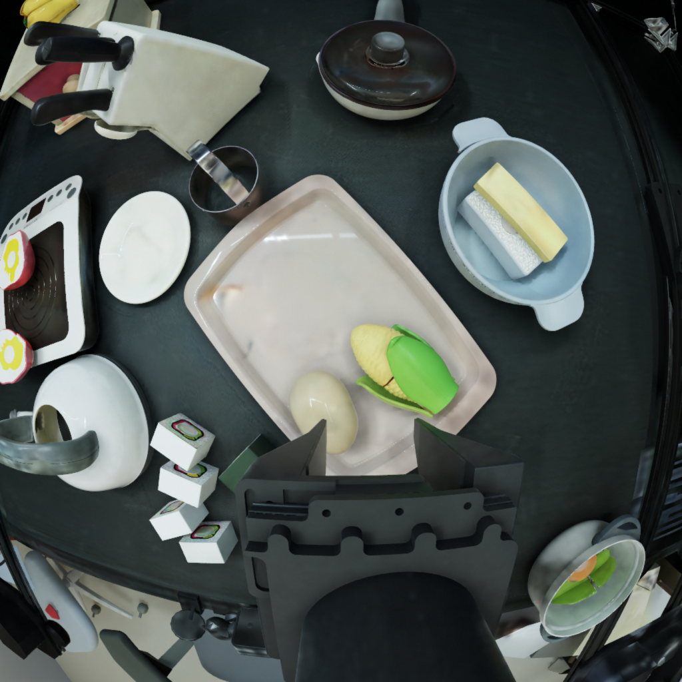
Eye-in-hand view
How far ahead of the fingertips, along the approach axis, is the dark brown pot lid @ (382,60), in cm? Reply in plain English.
Measured along the approach axis, the fingertips are short of the dark brown pot lid @ (382,60) by 2.0 cm.

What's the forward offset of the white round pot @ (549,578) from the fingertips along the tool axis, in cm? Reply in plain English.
The fingertips would draw level with the white round pot @ (549,578) after a forward move of 2.6 cm.

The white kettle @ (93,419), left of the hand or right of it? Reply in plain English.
Relative to the gripper, the white kettle @ (93,419) is on the left.

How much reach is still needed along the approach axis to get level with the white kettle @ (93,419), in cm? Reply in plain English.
Measured along the approach axis, the fingertips are short of the white kettle @ (93,419) by 2.4 cm.

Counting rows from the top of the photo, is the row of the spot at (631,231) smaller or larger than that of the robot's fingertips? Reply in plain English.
The row number is smaller for the spot at (631,231).

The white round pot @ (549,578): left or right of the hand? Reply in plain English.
Relative to the gripper, the white round pot @ (549,578) is on the right.

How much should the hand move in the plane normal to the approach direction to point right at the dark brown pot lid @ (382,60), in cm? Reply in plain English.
The in-plane displacement from the gripper axis to the dark brown pot lid @ (382,60) amounts to 1.6 cm right and 26.2 cm up.

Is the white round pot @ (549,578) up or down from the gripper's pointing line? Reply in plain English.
For pointing at the white round pot @ (549,578), the required vertical shift in the gripper's frame is down.

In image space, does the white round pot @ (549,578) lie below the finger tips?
Yes.

